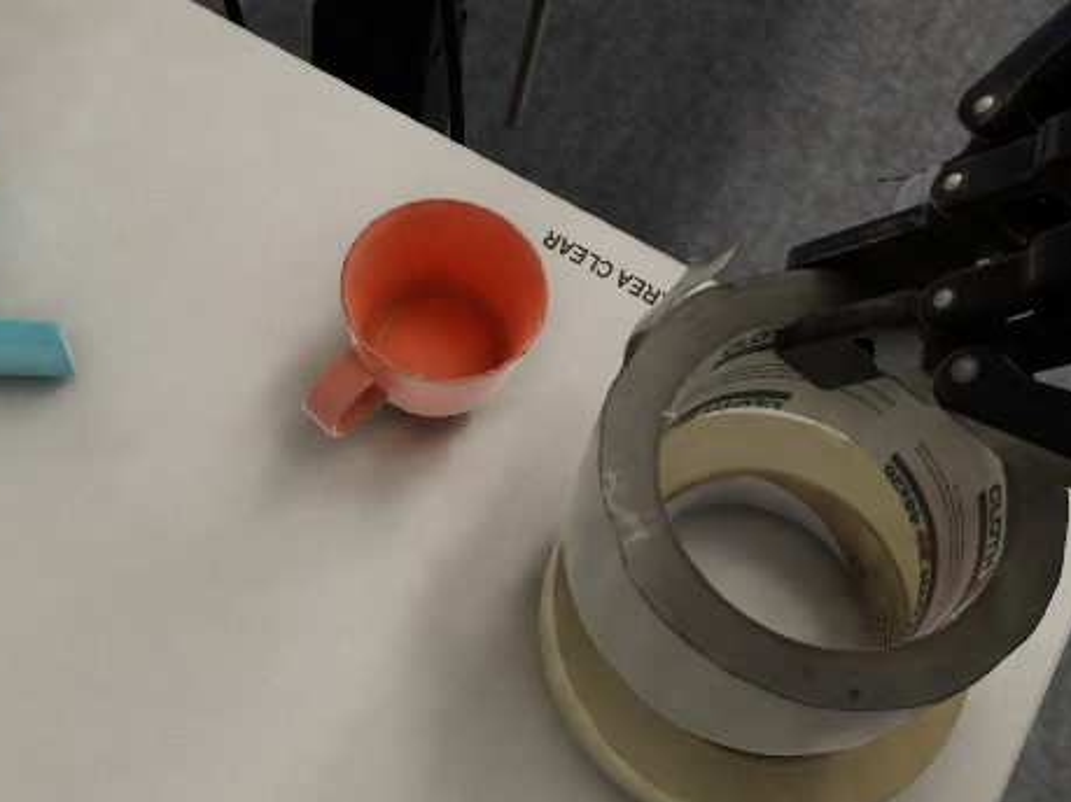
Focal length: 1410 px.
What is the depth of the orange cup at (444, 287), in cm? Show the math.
Real span ≈ 6.2 cm
Edge pixels: (409, 412), (469, 203)
Span in the image = sqrt((469 - 409)^2 + (412 - 203)^2) = 217 px
Depth = focal length * real span / span in the image = 1410 * 6.2 / 217 = 40.3 cm
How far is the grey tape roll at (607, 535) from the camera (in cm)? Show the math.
Real span ≈ 10.0 cm
Edge pixels: (628, 338), (947, 699)
Span in the image = sqrt((947 - 628)^2 + (699 - 338)^2) = 482 px
Depth = focal length * real span / span in the image = 1410 * 10.0 / 482 = 29.3 cm
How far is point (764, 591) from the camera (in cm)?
41.0
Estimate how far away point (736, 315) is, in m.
0.32
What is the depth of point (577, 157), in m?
1.32
